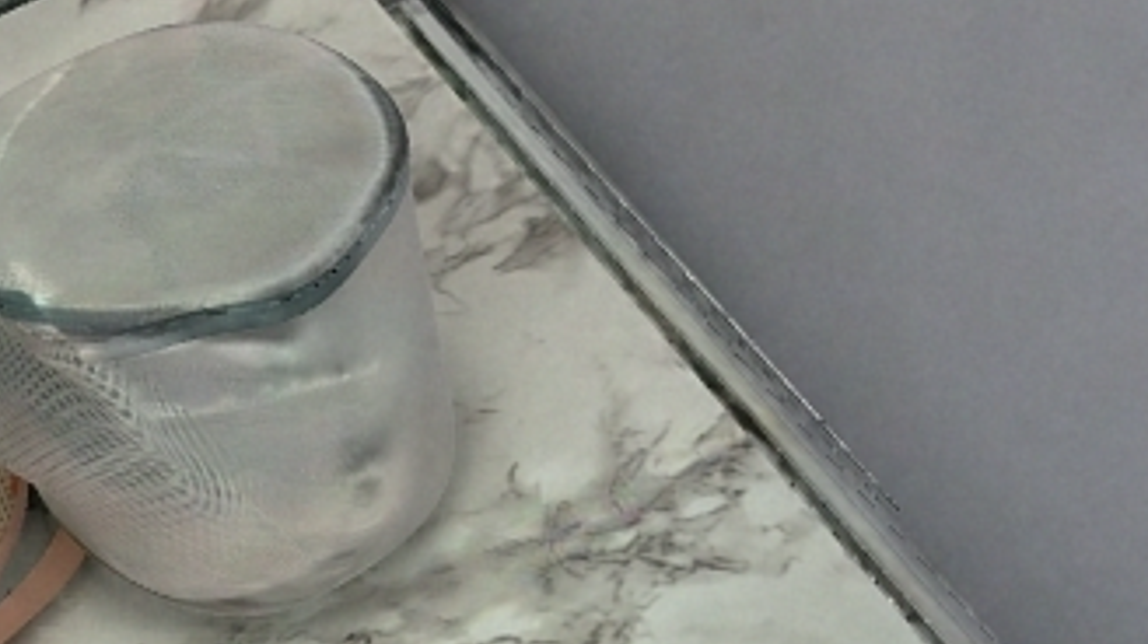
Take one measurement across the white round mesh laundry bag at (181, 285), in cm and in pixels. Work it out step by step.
True size ~ 21.5 cm
Endpoints: (140, 31), (236, 615)
Apparent size = sqrt((236 - 140)**2 + (615 - 31)**2) = 592 px
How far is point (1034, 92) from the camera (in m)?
0.66
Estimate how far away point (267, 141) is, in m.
0.70
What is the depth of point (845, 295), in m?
0.80
